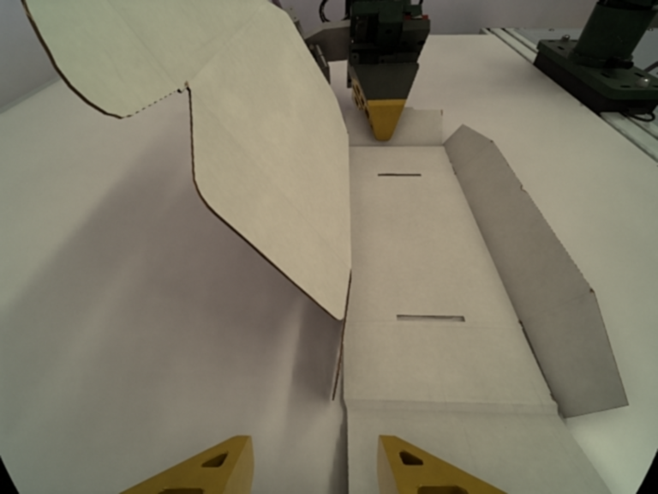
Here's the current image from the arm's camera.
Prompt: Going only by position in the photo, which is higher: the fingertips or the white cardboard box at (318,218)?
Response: In the photo, the white cardboard box at (318,218) appears higher than the fingertips.

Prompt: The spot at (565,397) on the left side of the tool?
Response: No

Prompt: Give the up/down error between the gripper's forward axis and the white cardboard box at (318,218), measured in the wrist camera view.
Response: Shift 2.1 in up to line up.

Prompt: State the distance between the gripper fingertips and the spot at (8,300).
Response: Distance is 8.5 in.

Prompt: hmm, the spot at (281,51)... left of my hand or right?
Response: The answer is left.

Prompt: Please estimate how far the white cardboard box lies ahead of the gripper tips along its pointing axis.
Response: Still 2.7 in.

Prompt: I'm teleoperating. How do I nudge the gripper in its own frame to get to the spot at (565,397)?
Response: Move 4.4 in right, 0.9 in down and 1.7 in forward.

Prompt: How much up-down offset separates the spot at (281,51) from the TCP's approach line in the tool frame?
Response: It's 5.2 in up.

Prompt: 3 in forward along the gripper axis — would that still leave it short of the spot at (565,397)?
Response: No

